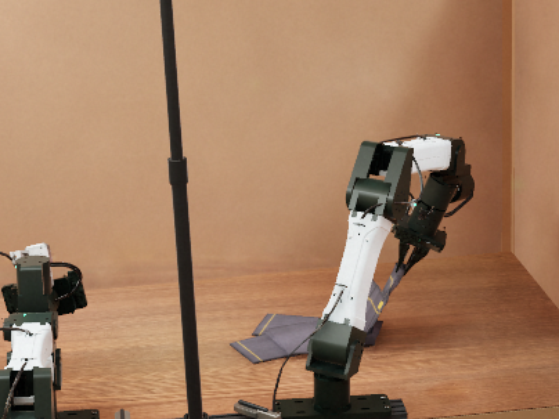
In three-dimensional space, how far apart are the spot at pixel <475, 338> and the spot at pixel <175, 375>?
around 0.57 m
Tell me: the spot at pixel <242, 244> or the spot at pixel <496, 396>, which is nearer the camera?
the spot at pixel <496, 396>
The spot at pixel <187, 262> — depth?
around 2.76 m
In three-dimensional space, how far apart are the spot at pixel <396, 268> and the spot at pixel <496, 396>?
around 0.35 m
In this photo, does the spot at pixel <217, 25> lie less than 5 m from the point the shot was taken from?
yes
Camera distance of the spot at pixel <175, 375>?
around 3.12 m
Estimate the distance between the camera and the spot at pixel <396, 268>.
around 3.19 m
